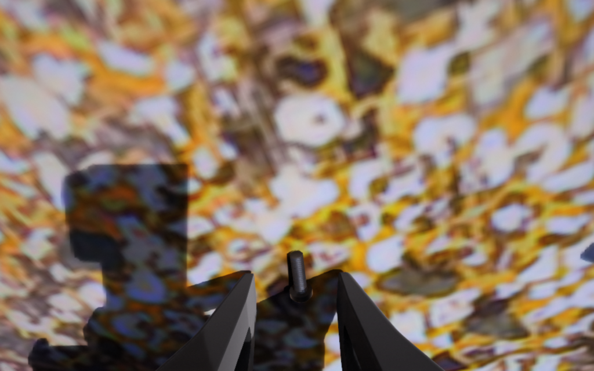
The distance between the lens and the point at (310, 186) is 9.4 centimetres.
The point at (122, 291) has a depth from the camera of 11.3 centimetres.
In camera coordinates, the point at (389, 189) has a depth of 9.5 centimetres.
